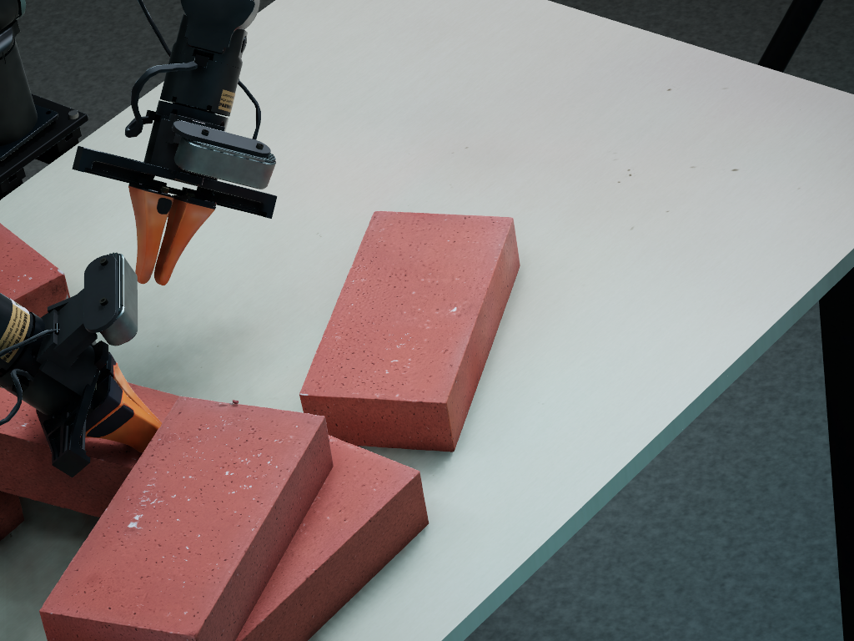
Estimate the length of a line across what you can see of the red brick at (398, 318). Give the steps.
Real size ~ 12.8 cm
Edges: (338, 297), (489, 351)
Apparent size = sqrt((489 - 338)**2 + (351 - 297)**2) = 160 px
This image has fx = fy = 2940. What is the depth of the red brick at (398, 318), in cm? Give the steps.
Depth = focal length * real size / apparent size = 2940 * 12.8 / 160 = 235.2 cm
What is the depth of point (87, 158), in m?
2.300
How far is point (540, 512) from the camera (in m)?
2.176
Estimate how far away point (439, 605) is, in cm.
211.1
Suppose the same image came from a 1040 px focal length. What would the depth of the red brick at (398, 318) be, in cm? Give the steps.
Depth = focal length * real size / apparent size = 1040 * 12.8 / 160 = 83.2 cm
